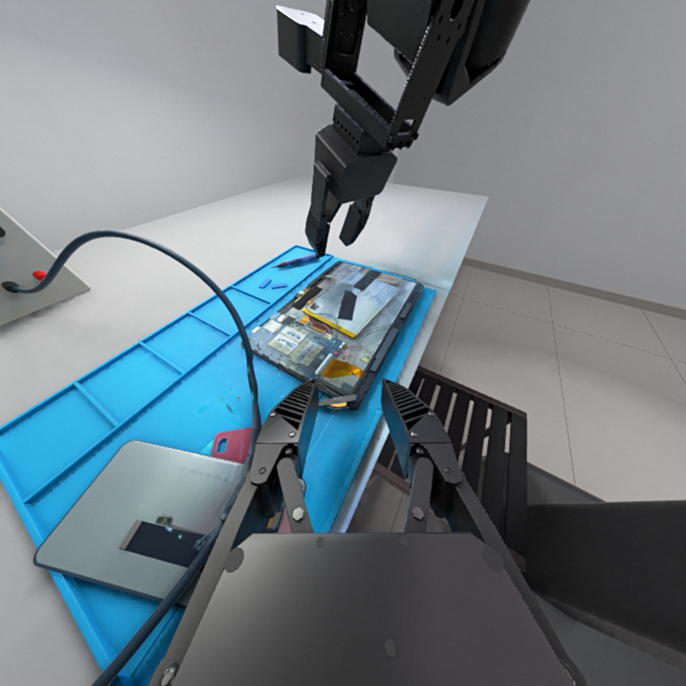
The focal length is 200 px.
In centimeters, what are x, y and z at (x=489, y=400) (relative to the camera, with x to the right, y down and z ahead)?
(42.9, 16.9, 58.2)

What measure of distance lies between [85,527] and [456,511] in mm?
238

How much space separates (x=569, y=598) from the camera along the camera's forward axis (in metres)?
0.381

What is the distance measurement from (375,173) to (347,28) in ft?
0.330

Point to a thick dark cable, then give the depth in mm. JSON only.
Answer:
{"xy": [148, 625], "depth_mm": 107}

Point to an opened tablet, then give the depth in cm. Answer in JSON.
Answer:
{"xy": [335, 366], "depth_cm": 21.9}

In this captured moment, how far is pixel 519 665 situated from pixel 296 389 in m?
0.131

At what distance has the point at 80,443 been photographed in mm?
177

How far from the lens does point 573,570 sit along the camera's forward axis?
0.385m

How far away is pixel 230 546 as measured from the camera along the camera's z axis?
0.068 meters

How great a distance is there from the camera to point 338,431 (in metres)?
0.183

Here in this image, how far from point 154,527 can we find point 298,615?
0.165 m

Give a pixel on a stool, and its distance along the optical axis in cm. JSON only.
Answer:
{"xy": [512, 525], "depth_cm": 40.9}

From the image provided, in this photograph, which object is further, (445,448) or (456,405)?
(456,405)

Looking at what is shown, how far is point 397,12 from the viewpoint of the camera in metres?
0.133

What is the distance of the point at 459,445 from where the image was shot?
506mm

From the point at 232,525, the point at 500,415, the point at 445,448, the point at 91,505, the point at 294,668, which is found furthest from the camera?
the point at 500,415

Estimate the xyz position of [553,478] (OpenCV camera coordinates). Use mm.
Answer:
(661, 425, 623)

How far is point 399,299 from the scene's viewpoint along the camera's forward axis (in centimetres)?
29.5

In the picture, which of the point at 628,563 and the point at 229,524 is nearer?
the point at 229,524
